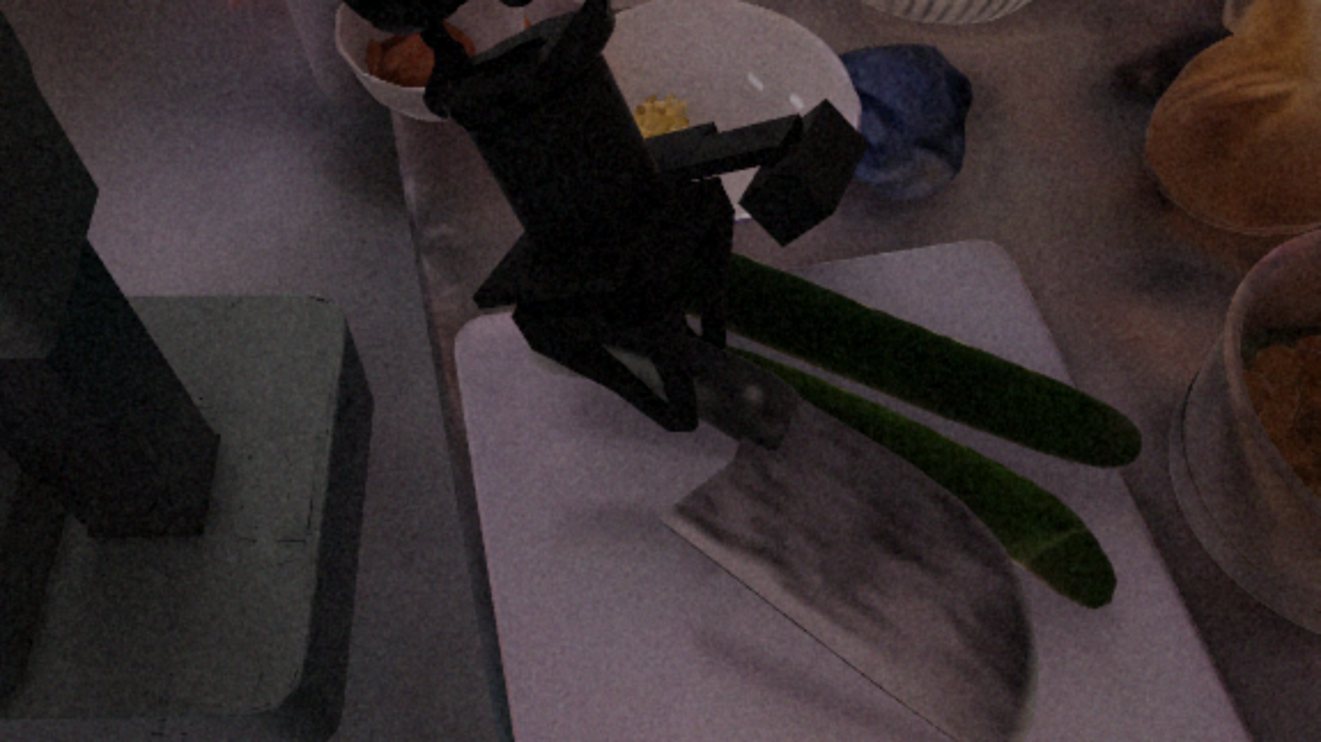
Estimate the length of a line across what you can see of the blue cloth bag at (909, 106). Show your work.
Actual span ≈ 9.6 cm
Edges: (901, 44), (922, 197)
Span in pixels = √((922 − 901)² + (197 − 44)²) = 154 px
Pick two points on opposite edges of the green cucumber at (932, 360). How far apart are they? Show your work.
Actual span ≈ 3.9 cm
Edges: (914, 406), (942, 335)
Span in pixels = √((942 − 914)² + (406 − 335)²) = 76 px
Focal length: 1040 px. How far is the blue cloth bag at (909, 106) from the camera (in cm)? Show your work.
Depth = focal length × actual span ÷ span in pixels = 1040 × 9.6 ÷ 154 = 64.8 cm
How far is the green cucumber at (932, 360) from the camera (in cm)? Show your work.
Depth = focal length × actual span ÷ span in pixels = 1040 × 3.9 ÷ 76 = 53.4 cm
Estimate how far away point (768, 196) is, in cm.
34.1
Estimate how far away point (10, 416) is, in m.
0.873
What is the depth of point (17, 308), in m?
0.710
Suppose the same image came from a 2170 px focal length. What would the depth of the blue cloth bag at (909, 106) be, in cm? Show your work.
Depth = focal length × actual span ÷ span in pixels = 2170 × 9.6 ÷ 154 = 135.3 cm
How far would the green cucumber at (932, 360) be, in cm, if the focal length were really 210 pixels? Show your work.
Depth = focal length × actual span ÷ span in pixels = 210 × 3.9 ÷ 76 = 10.8 cm
